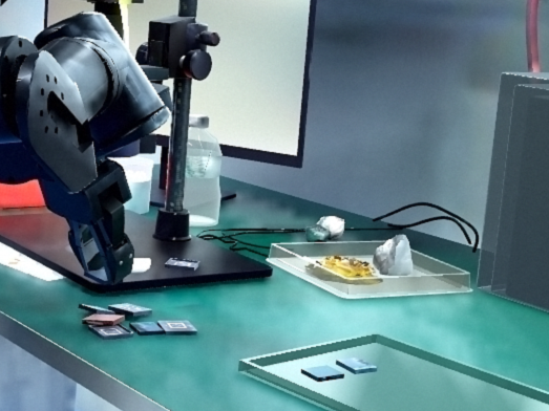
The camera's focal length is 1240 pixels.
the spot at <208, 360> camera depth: 1.27 meters
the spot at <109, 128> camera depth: 1.11 meters
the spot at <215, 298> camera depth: 1.50 meters
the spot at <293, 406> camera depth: 1.16 meters
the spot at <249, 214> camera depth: 2.04 meters
